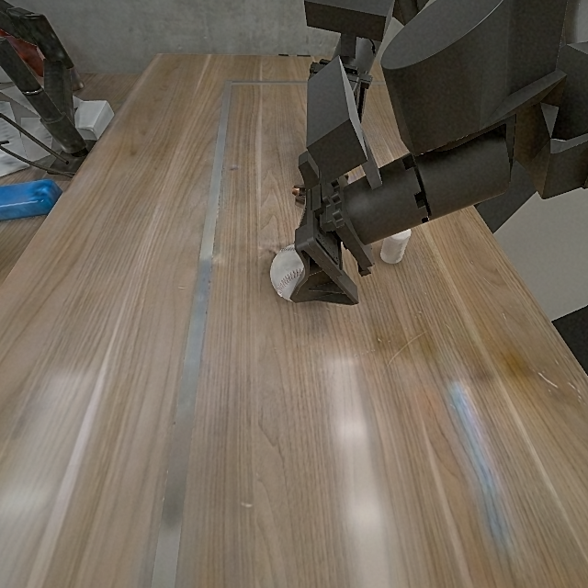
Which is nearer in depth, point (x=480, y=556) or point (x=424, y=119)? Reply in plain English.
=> Should be point (x=424, y=119).
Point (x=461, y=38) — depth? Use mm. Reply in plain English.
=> Close to 103 millimetres.
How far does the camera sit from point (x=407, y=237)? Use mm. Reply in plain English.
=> I'd say 320 millimetres.
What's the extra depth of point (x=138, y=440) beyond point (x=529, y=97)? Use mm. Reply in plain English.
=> About 115 millimetres.
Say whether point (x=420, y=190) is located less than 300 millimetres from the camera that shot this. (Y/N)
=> Y
